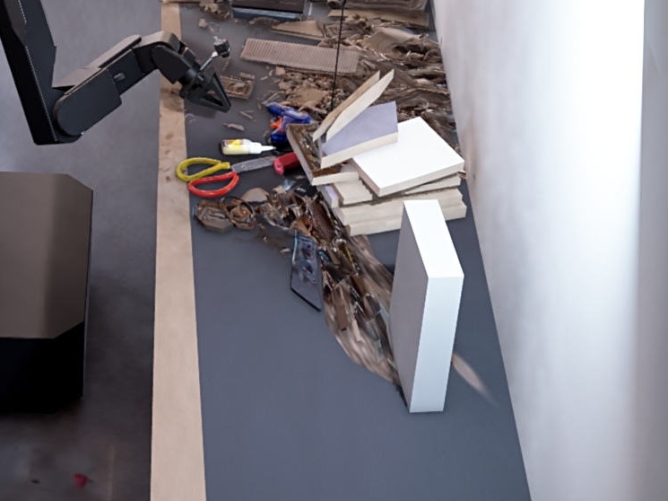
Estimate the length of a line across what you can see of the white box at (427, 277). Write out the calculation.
Physical span ≈ 36.8 cm
Edge pixels: (410, 411), (438, 203)
Apparent span = √((438 - 410)² + (411 - 203)²) = 210 px
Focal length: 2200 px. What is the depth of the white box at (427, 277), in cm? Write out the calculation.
Depth = focal length · physical span / apparent span = 2200 · 36.8 / 210 = 385.5 cm
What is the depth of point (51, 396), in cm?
472.4
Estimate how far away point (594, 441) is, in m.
3.265
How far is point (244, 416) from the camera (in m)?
3.814
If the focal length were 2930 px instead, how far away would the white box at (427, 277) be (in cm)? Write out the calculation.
Depth = focal length · physical span / apparent span = 2930 · 36.8 / 210 = 513.4 cm
